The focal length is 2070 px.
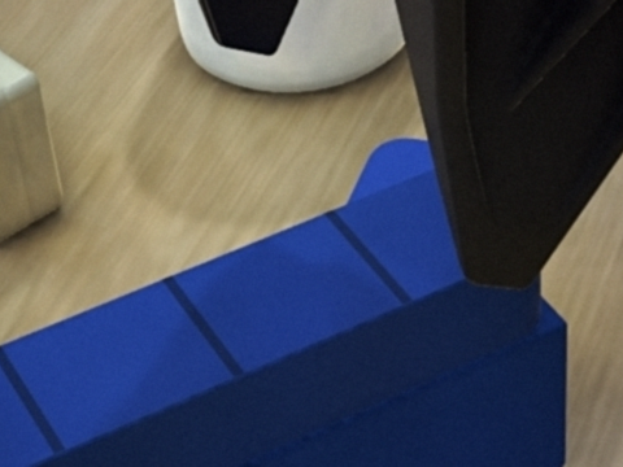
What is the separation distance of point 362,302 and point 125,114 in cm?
28.6

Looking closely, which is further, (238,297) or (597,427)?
(597,427)

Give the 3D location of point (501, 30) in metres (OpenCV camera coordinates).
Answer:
(0.025, -0.026, 0.269)

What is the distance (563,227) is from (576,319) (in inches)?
9.60

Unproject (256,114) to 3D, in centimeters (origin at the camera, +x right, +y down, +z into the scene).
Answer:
(-1.6, -3.5, 61.7)

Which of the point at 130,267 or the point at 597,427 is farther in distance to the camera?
the point at 130,267

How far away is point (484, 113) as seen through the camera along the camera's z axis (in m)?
0.276

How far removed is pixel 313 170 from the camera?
0.594 meters

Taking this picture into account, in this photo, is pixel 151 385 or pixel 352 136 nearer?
pixel 151 385

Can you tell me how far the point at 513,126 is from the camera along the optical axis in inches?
11.04

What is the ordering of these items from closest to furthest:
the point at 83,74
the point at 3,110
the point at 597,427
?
1. the point at 597,427
2. the point at 3,110
3. the point at 83,74

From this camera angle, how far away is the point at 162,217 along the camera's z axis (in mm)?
584

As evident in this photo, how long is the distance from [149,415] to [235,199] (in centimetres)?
25.8

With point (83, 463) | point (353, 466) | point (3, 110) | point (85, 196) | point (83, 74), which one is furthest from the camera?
point (83, 74)

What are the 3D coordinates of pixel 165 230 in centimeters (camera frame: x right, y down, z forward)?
(-4.1, -0.1, 57.9)

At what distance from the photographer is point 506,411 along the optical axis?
37.5 centimetres

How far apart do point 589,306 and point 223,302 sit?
0.210 meters

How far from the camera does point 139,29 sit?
0.656 meters

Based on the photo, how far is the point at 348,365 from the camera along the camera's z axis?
348 millimetres

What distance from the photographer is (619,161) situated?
1.923ft

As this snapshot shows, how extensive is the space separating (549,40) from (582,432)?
25.0cm

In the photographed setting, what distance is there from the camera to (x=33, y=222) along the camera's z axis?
58.6cm

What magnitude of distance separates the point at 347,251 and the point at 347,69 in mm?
266
